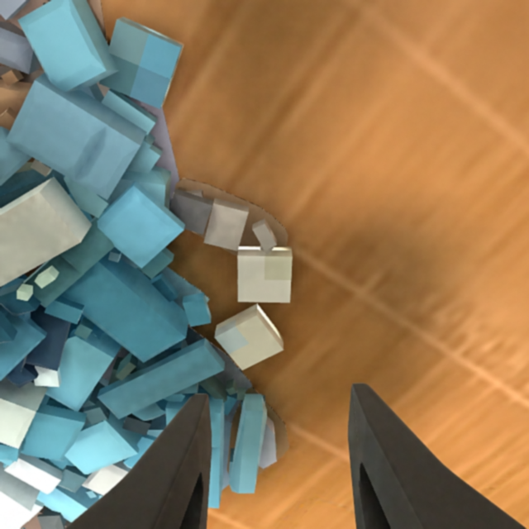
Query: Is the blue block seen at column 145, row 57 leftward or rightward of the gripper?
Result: Left.
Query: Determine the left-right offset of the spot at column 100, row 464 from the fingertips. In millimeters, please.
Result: Left 58 millimeters.
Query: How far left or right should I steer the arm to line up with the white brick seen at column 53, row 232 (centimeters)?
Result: Left 5.2 centimeters.
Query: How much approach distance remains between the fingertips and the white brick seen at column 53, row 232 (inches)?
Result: Roughly 1.3 inches.
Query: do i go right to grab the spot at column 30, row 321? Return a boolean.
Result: False
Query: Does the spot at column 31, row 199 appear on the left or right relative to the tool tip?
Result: Left.
